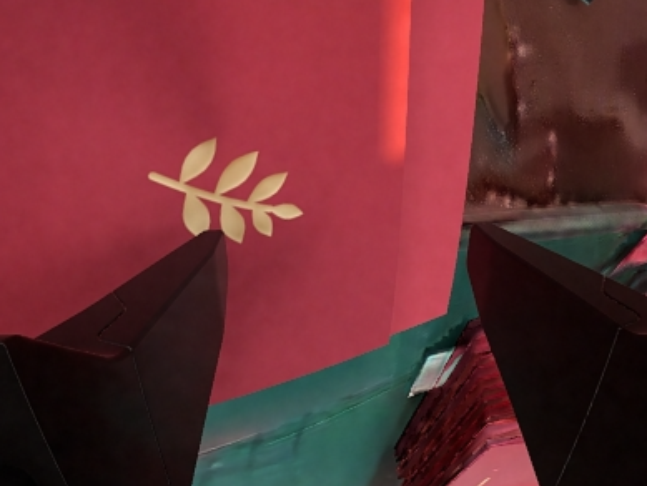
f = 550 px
distance the spot at (391,275) to the small white rectangle at pixel (429,371) (centimeters)	16.8
depth reading for the spot at (143,60) (centimeters)	10.3
line length the spot at (310,100) to the spot at (266,282) (centimeters)	5.0
straight-line distance the spot at (210,59) to the spot at (143,60) (centimeters)	1.4
